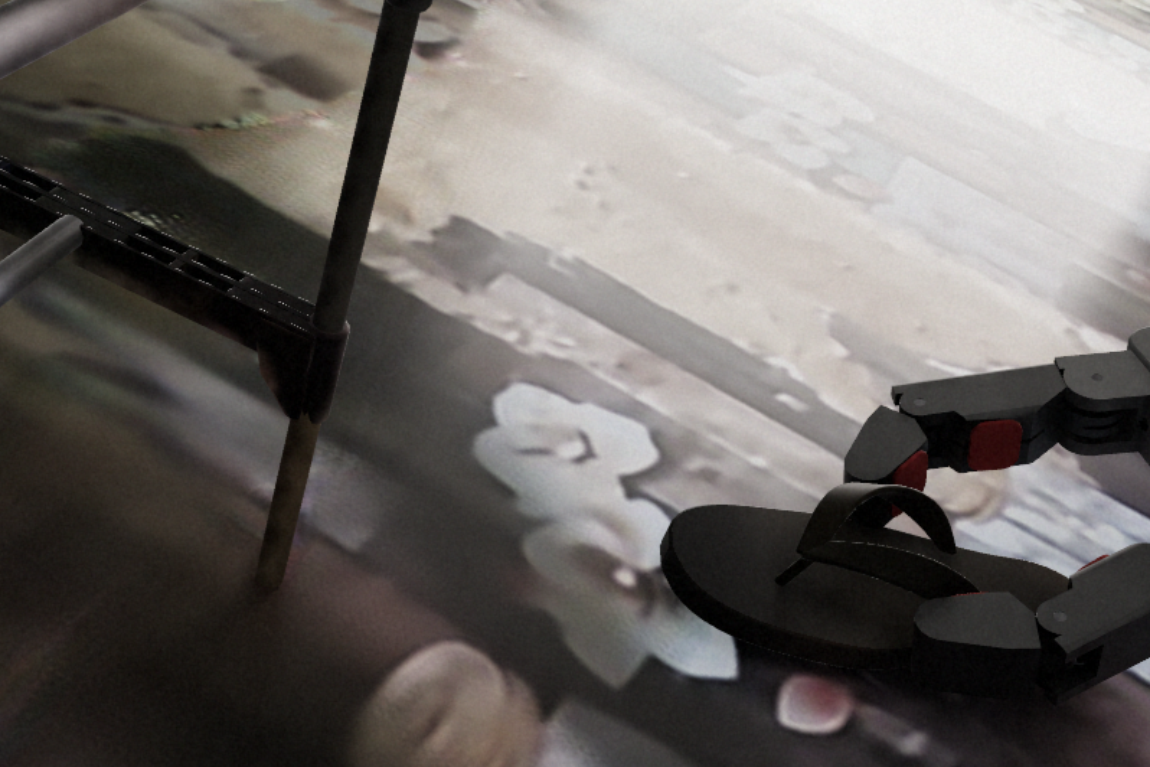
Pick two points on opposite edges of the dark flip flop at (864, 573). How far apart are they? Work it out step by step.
Physical size ≈ 9.2 cm
Endpoints: (864, 482), (864, 670)
Size in the image = 670 - 482 = 188 px
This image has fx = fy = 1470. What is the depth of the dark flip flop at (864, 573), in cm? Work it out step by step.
Distance = focal length * physical size / size in the image = 1470 * 9.2 / 188 = 71.9 cm
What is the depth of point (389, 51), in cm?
46.2
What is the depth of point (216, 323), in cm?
53.9
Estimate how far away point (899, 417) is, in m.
0.775
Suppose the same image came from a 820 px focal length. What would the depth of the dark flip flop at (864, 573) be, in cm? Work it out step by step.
Distance = focal length * physical size / size in the image = 820 * 9.2 / 188 = 40.1 cm
